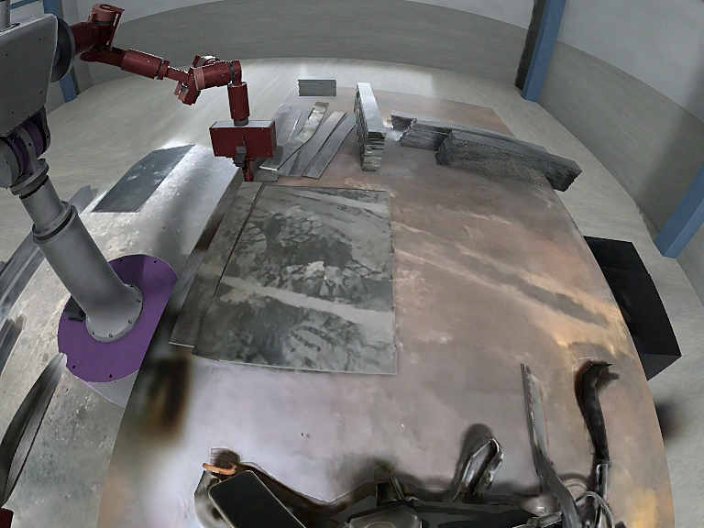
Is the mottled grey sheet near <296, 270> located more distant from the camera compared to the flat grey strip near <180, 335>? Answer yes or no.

yes

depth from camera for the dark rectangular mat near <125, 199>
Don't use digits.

one thousand eight hundred thirty-five millimetres

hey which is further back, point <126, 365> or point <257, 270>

point <126, 365>

